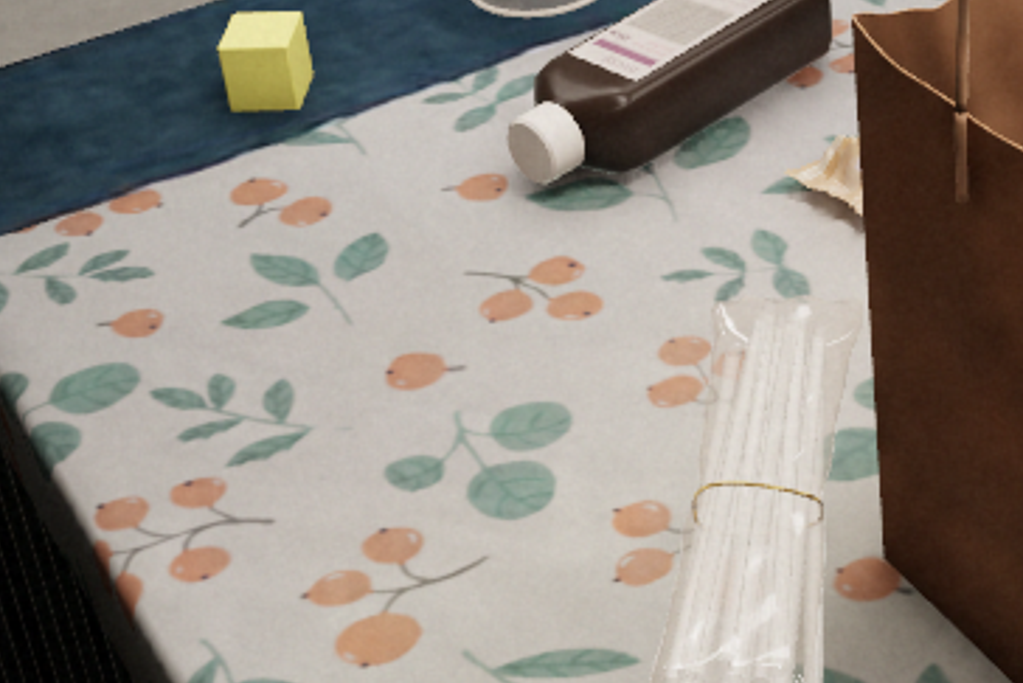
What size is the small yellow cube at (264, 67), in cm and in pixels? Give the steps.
Real span ≈ 4.5 cm
Opposite edges: (262, 14), (266, 109)
Span in pixels = √((266 − 262)² + (109 − 14)²) = 95 px
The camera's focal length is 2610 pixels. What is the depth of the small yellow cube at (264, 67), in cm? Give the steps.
Depth = focal length × real span / span in pixels = 2610 × 4.5 / 95 = 123.6 cm
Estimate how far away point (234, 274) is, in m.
1.11
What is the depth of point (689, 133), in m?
1.15
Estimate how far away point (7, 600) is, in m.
1.46
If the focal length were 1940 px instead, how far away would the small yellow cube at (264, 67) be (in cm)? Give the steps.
Depth = focal length × real span / span in pixels = 1940 × 4.5 / 95 = 91.9 cm
